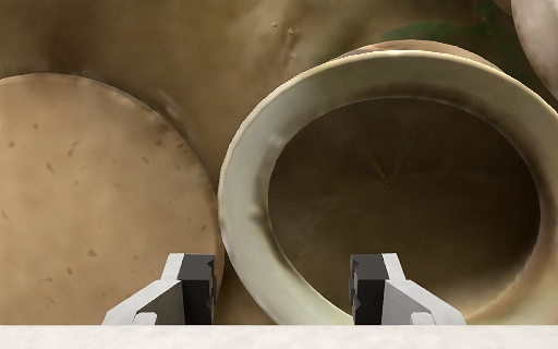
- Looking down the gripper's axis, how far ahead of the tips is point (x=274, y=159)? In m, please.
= 0.040
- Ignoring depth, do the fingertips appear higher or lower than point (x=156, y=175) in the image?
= lower
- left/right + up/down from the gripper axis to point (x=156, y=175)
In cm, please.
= left: 8.3 and down: 4.8
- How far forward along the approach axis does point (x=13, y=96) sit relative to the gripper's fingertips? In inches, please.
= 8.0
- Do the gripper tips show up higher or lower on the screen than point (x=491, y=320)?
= higher
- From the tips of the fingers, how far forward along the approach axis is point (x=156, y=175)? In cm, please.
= 18.3
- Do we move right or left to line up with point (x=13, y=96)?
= left
